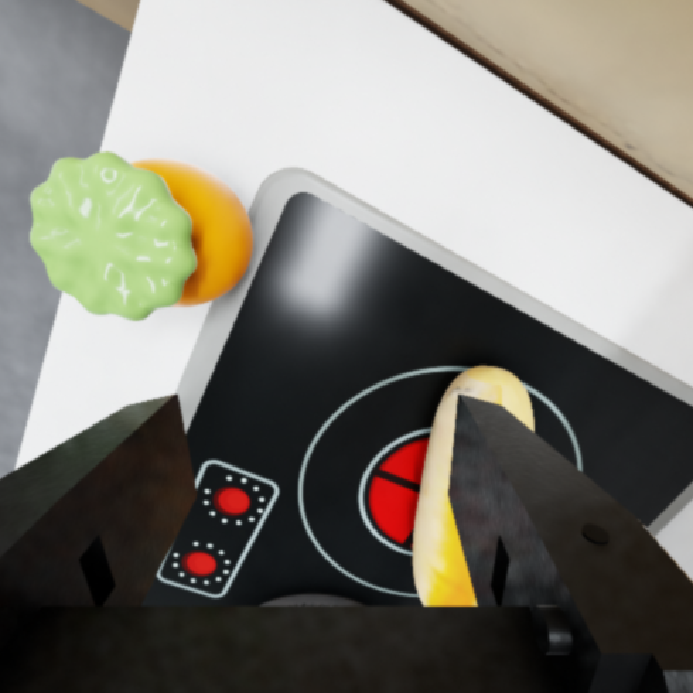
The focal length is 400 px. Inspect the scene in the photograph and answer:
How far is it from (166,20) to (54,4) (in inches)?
25.45

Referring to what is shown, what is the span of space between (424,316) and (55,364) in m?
0.14

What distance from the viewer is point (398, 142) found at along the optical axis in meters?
0.12

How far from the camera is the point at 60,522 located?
1.92 inches

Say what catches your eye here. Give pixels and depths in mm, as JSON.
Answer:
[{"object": "orange green toy", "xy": [183, 219], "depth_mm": 86}]

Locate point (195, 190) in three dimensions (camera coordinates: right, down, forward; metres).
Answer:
(-0.037, -0.038, 0.101)

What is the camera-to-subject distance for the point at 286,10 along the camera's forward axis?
0.11 meters

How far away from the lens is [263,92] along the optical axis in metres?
0.12

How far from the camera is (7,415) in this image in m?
0.75

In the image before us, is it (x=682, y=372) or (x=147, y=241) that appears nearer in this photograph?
(x=147, y=241)

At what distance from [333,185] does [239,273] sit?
0.04m

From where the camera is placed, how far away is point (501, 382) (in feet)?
0.41

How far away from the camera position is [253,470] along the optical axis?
0.16 metres

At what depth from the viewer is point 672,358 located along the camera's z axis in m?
0.15

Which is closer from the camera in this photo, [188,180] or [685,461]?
[188,180]

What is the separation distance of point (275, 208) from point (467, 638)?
121 millimetres

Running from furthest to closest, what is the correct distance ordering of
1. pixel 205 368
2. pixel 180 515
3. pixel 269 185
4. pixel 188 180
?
pixel 205 368 > pixel 269 185 > pixel 188 180 > pixel 180 515

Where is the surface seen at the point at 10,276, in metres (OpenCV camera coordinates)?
(-0.539, -0.111, 0.668)
